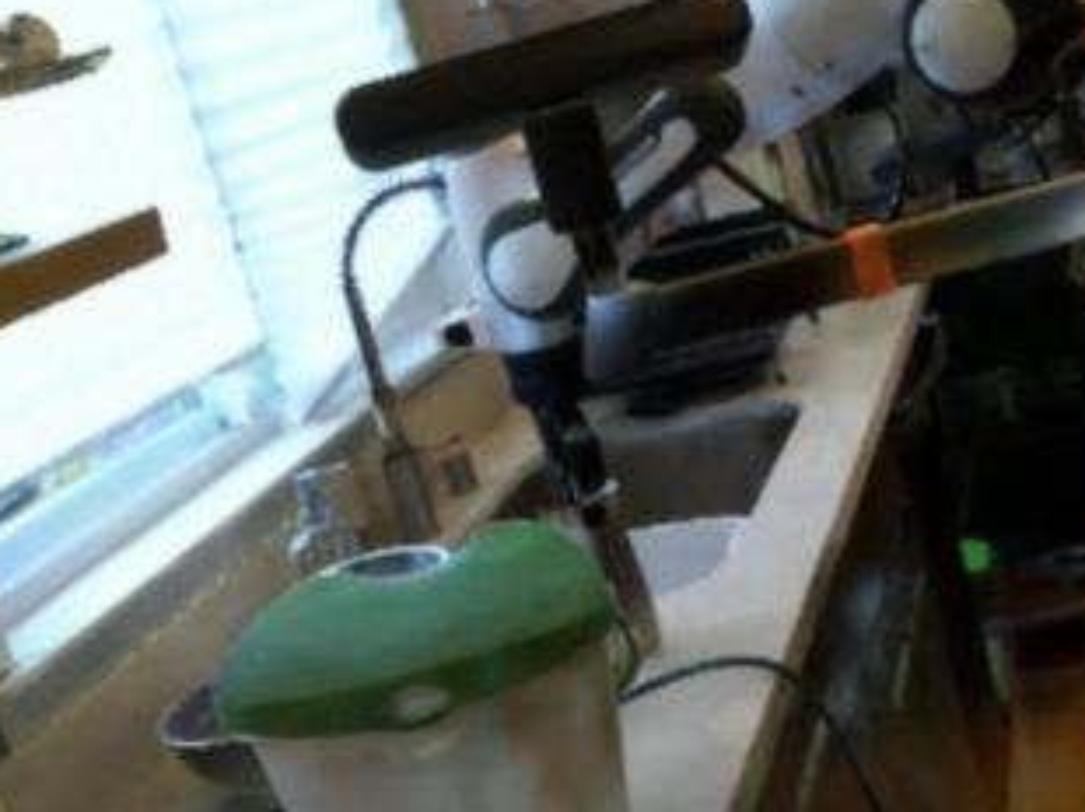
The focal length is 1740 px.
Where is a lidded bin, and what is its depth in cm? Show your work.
Pixel: (390, 768)
Edges: (280, 798), (615, 699)
Size in the image = √((615 − 280)² + (798 − 699)²) = 349 px
Physical size ≈ 23.2 cm
Depth = focal length × physical size / size in the image = 1740 × 23.2 / 349 = 115.7 cm
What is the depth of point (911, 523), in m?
2.41
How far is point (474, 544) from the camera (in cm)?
127.7
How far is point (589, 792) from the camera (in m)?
1.16
